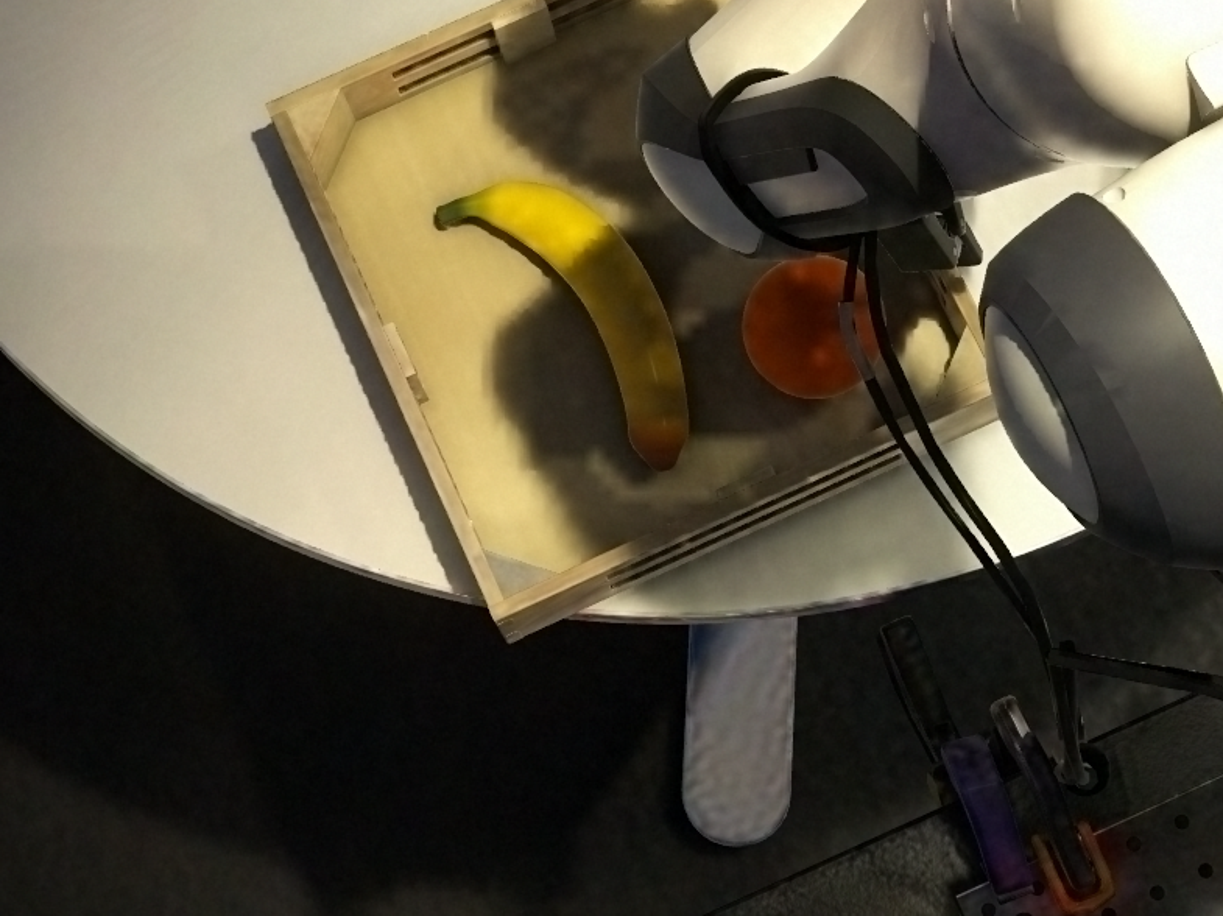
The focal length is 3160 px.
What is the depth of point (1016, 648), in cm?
232.6
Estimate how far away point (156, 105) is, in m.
1.671
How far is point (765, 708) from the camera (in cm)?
229.6
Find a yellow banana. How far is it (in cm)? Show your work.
Pixel: (625, 320)
Endpoints: (493, 185), (688, 413)
Size in pixels = √((688 - 493)² + (413 - 185)²) = 300 px
True size ≈ 15.8 cm
Distance = focal length × true size / size in pixels = 3160 × 15.8 / 300 = 166.4 cm
